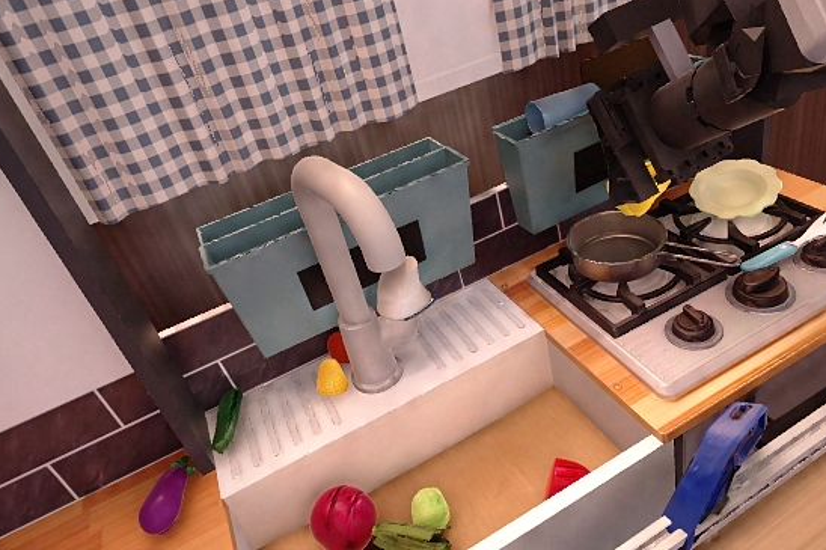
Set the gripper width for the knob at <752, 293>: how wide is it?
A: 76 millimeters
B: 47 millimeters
B: 47 millimeters
